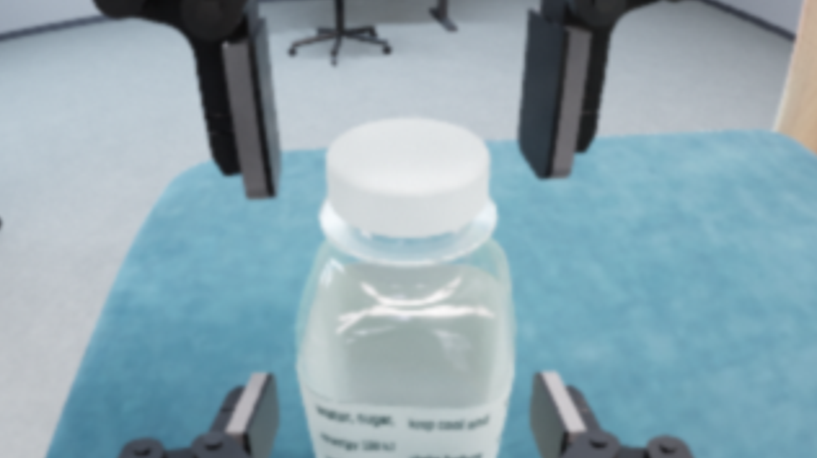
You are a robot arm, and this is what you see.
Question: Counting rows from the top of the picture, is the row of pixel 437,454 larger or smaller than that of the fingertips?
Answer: larger

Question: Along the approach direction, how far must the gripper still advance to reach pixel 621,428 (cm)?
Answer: 6.5 cm

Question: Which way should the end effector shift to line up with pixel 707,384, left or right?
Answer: right

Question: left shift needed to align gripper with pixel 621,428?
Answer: no

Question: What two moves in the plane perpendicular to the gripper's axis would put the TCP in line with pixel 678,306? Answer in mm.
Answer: right by 185 mm and down by 41 mm

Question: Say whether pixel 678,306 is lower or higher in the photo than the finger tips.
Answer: higher

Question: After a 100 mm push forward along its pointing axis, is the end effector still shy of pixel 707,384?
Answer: no

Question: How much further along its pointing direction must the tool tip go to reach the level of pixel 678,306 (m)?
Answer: 0.150 m

